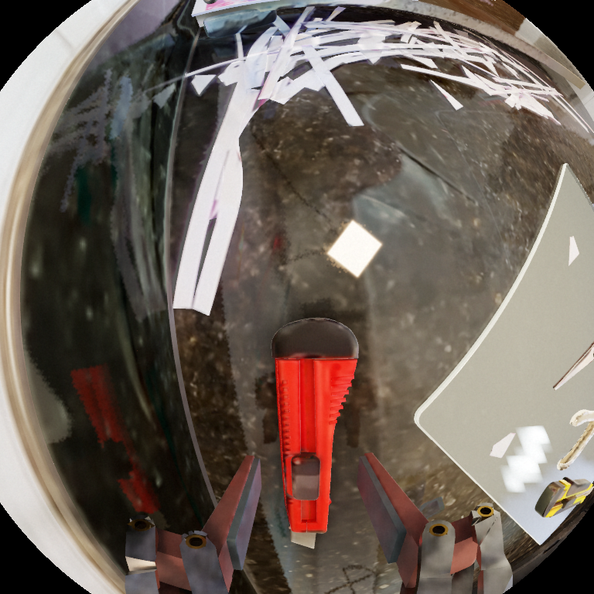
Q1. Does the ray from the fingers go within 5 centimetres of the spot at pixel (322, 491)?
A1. Yes.

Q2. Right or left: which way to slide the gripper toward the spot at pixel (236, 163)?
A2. Left.

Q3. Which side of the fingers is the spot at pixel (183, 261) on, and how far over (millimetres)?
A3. 75 millimetres left.

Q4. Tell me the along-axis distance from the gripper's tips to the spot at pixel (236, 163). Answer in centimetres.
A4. 1.1 centimetres.

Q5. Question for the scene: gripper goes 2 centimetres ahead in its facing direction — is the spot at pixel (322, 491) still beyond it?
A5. No.

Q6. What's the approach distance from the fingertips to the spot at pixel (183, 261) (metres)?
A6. 0.017 metres.

